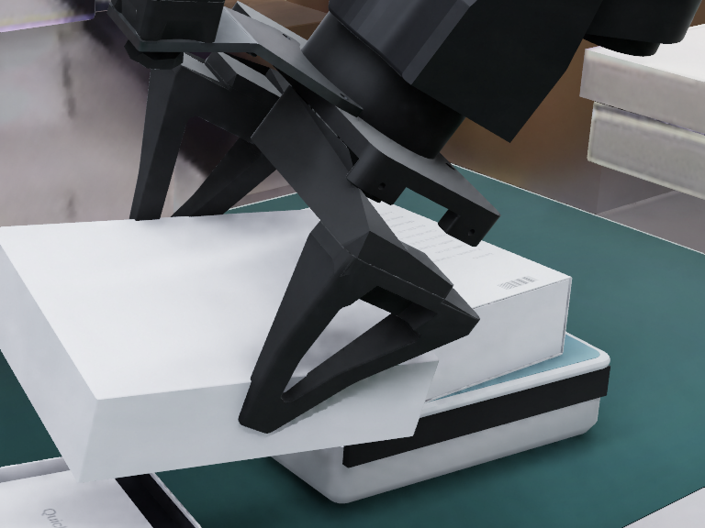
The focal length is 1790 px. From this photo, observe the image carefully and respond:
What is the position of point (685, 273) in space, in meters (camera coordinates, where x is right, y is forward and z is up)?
(0.185, 0.992, -0.005)

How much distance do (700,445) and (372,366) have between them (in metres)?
0.266

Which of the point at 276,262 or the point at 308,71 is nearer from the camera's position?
the point at 308,71

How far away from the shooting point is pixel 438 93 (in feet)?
1.806

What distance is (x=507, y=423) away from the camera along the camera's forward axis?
2.473 feet

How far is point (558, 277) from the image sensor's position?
760 millimetres

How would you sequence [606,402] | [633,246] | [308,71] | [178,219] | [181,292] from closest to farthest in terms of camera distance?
1. [308,71]
2. [181,292]
3. [178,219]
4. [606,402]
5. [633,246]

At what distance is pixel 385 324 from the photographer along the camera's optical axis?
57.8cm

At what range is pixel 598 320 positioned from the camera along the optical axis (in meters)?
0.920

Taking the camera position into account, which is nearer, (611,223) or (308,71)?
(308,71)

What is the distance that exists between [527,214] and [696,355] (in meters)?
0.208

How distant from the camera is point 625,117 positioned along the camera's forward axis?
1109 mm

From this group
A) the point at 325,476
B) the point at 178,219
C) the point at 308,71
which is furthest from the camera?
the point at 325,476

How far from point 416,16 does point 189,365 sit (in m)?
0.131

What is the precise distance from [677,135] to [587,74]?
2.96 inches

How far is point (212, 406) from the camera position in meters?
0.566

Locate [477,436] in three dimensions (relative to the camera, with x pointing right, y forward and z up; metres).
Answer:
(0.052, 0.745, -0.072)

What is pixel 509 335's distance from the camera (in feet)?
2.442

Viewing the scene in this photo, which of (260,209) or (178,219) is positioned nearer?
(178,219)

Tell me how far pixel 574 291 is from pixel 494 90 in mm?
406

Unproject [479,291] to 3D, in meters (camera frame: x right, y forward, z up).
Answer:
(0.052, 0.738, -0.012)

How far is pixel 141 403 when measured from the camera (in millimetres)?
550

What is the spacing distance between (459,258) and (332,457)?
4.56 inches
